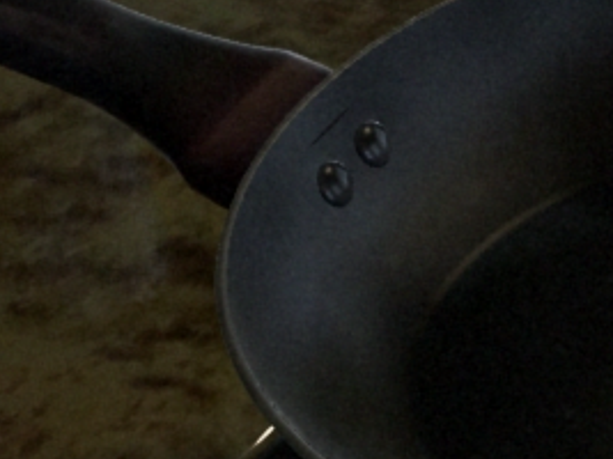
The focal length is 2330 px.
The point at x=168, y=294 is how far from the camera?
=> 67.0 centimetres.
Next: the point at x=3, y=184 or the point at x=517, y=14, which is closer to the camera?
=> The point at x=517, y=14.
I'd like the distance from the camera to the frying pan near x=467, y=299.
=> 46.9 centimetres.
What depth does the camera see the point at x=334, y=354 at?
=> 44.3 centimetres.
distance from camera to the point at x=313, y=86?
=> 47.9 centimetres.
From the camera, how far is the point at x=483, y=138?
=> 49.1 centimetres.
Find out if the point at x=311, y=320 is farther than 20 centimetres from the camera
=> Yes.
